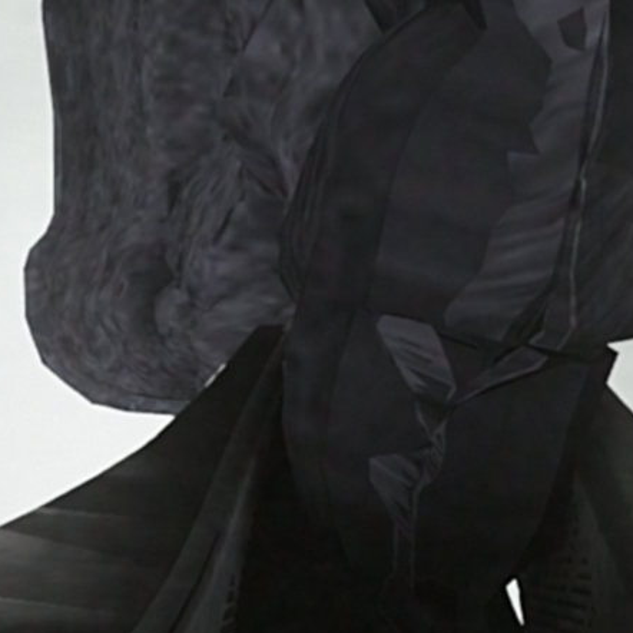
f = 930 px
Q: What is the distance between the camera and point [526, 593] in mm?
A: 107 millimeters
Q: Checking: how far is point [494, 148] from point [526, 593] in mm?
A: 55 millimeters
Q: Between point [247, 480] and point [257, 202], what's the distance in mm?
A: 64 millimeters
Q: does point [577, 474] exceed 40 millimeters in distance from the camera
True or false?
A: True
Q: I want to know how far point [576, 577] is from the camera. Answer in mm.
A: 87 millimeters
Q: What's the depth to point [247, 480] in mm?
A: 86 millimeters
